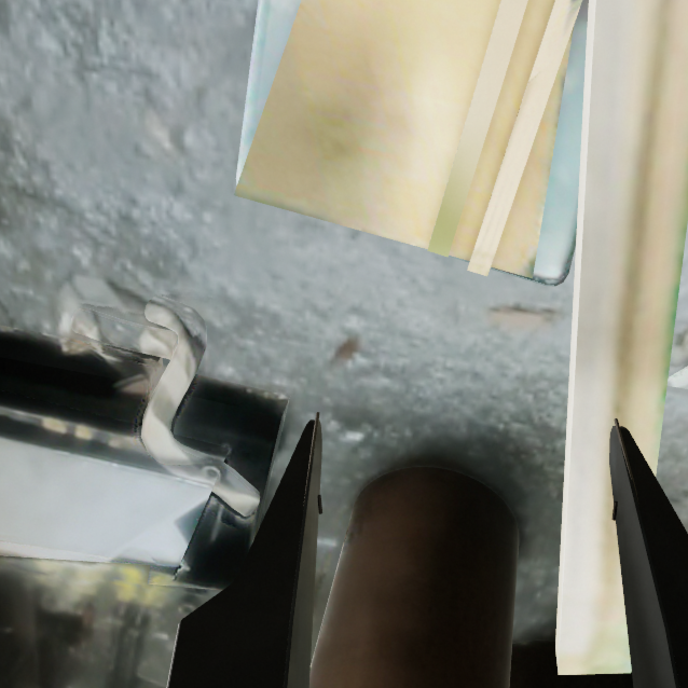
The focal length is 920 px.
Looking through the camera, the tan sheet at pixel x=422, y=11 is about 52.9 cm away.
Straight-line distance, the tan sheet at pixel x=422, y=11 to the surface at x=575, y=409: 43.7 cm.
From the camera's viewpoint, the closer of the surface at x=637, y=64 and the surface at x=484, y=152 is the surface at x=637, y=64.
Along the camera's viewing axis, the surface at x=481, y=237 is 60.3 cm out.
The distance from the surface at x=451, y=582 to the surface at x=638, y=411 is 73.0 cm.
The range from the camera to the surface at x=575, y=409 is 14.4 cm.
